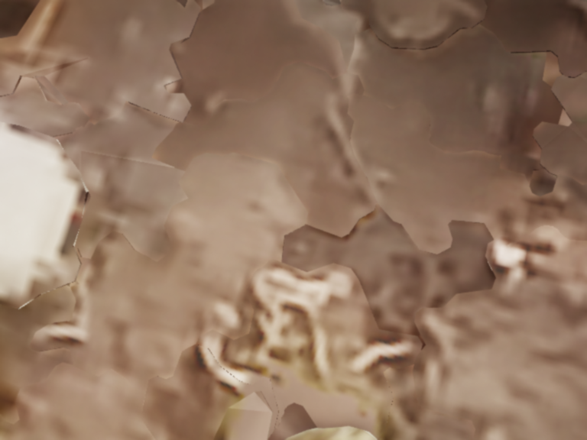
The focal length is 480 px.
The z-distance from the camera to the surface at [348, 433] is 0.08 m.
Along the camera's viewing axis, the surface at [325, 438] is 0.08 m out.
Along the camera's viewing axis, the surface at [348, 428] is 0.08 m out.
